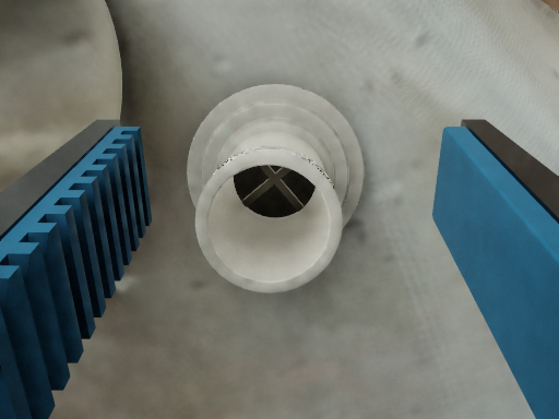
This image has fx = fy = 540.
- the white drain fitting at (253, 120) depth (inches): 5.7
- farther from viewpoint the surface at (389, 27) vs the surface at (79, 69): surface at (389, 27)
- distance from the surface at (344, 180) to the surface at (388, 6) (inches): 1.9
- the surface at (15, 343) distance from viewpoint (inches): 1.8
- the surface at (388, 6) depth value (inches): 5.7
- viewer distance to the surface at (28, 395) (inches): 1.9
